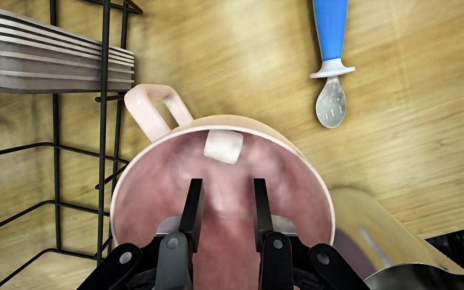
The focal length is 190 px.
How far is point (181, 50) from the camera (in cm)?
16.5
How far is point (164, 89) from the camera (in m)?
0.125
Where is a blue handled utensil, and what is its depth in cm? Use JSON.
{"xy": [328, 33], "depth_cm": 14.2}
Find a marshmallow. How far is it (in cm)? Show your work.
Pixel: (224, 152)
Endpoints: (206, 140), (240, 150)
Size in the image = √((240 - 206)² + (150 - 140)²) = 35 px
Physical size ≈ 2.8 cm
Distance = focal length × physical size / size in the image = 190 × 2.8 / 35 = 15.2 cm
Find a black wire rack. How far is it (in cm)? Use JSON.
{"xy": [103, 85], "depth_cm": 12.3}
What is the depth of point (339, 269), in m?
0.077
